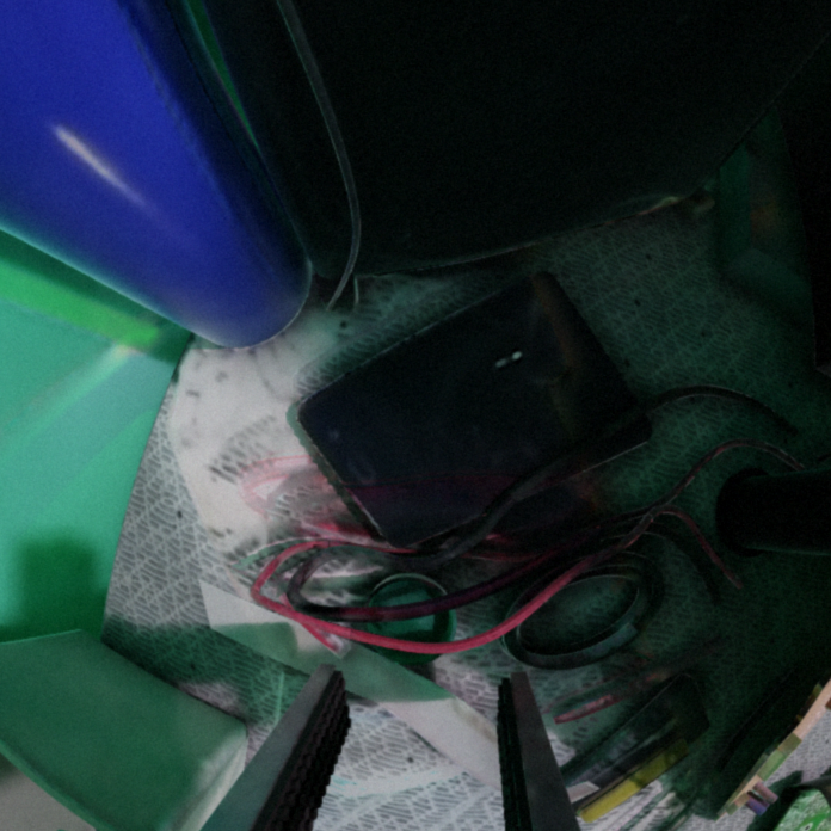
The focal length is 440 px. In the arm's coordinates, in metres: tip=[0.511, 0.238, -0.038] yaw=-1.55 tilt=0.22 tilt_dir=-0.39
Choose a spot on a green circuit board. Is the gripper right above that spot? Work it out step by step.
Green circuit board: pixel (794, 793)
Where the gripper would land: (423, 658)
Gap right in the picture ~ 0.195 m
Gap up in the picture ~ -0.123 m
Picture right, in the arm's axes = (cos(yaw), sin(yaw)) = (cos(-1.55), sin(-1.55)) = (0.021, -1.000)
Picture up, in the arm's axes = (-sin(yaw), cos(yaw)) = (1.000, 0.021)
Move = gap right * picture right + gap up * picture up = 0.195 * (0.021, -1.000) + (-0.123) * (1.000, 0.021) = (-0.119, -0.198) m
Goal = tip + move = (0.511, 0.238) + (-0.119, -0.198) = (0.392, 0.040) m
Distance to move = sqrt((-0.119)**2 + (-0.198)**2) = 0.231 m
Lined up (within 0.02 m)? 0.231 >= 0.02, so no
